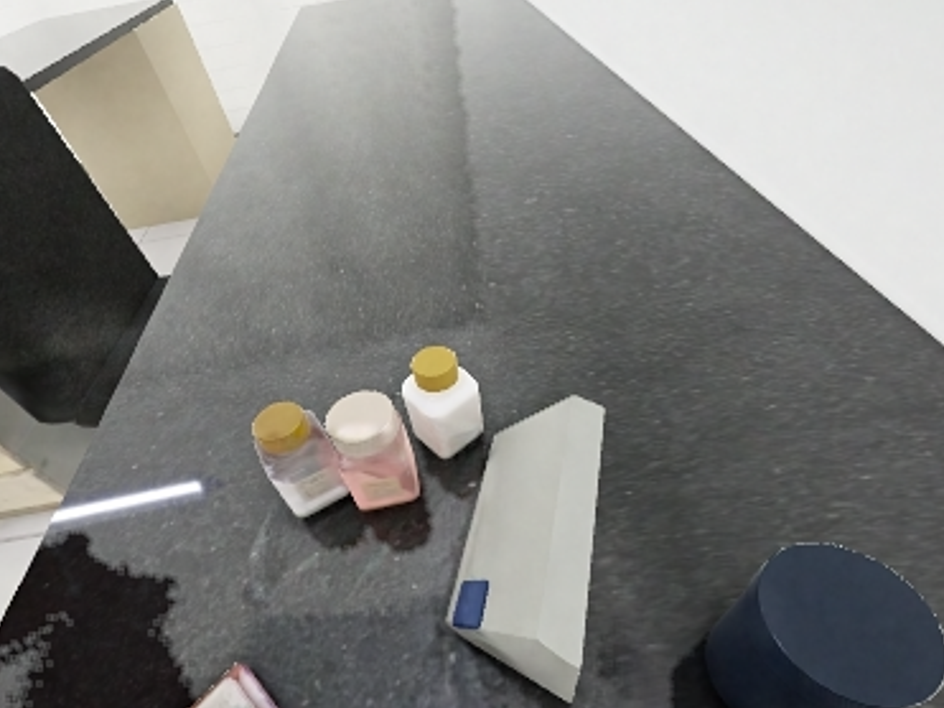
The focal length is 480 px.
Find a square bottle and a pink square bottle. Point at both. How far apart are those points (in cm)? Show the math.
Square bottle: at (433, 421), depth ≈ 28.6 cm
Pink square bottle: at (388, 482), depth ≈ 27.8 cm
Gap in the image plane ≈ 4.4 cm
Depth gap = 28.6 - 27.8 = 0.8 cm
Straight-line distance = sqrt(gap in the image plane^2 + depth gap^2) = sqrt(4.4^2 + 0.8^2) = 4.5 cm
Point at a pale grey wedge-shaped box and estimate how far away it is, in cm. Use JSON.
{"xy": [555, 480], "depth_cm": 22.5}
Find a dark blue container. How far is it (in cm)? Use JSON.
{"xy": [744, 696], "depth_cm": 19.3}
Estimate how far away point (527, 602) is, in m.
0.20
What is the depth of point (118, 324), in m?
1.01
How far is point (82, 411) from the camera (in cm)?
88.4
